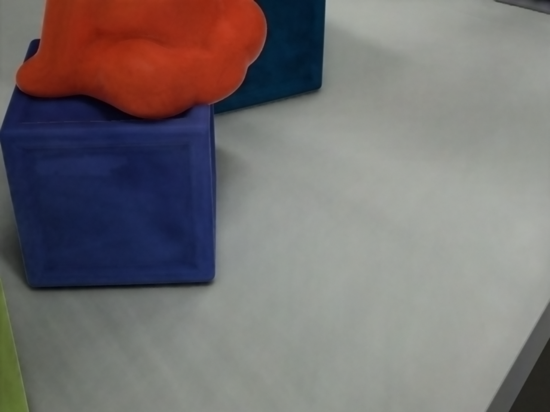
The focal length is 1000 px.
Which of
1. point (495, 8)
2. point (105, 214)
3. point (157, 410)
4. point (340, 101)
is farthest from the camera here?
point (495, 8)

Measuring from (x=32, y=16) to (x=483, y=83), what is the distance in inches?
7.58

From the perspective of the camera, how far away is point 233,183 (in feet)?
1.093

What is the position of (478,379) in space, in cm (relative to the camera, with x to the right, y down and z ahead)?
(5.4, 4.6, 26.5)

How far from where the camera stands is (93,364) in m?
0.268

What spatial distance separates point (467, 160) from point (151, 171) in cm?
12.6

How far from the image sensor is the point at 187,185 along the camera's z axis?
0.890ft

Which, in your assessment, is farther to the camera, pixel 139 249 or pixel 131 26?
pixel 139 249

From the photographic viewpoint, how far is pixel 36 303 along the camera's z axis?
287 mm

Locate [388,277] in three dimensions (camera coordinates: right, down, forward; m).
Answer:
(0.034, 0.021, 0.296)

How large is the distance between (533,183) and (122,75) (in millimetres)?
152

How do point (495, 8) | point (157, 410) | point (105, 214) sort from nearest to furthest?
point (157, 410) < point (105, 214) < point (495, 8)

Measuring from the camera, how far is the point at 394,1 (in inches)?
17.35

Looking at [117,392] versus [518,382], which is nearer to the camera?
[117,392]

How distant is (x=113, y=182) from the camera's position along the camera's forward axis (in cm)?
27.0

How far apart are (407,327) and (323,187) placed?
69 mm

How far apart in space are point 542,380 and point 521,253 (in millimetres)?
823

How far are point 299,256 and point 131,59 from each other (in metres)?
0.086

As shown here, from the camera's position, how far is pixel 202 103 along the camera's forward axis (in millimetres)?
267

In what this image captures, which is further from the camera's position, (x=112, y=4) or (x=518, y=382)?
(x=518, y=382)

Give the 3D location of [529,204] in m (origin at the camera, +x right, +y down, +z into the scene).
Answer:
(0.083, -0.001, 0.325)

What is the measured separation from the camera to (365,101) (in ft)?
1.228

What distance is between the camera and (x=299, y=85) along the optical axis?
0.374 meters
